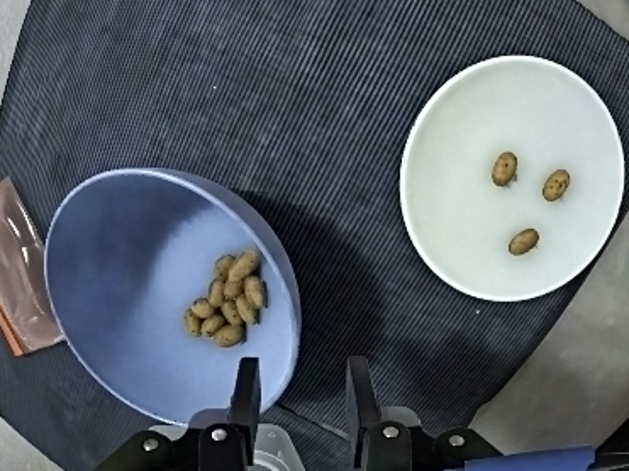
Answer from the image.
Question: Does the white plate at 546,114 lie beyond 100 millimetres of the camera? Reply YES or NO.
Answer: YES

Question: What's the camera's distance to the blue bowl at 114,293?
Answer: 240 millimetres

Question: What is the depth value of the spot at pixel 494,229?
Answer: 214 millimetres

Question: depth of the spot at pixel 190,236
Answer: 243 millimetres

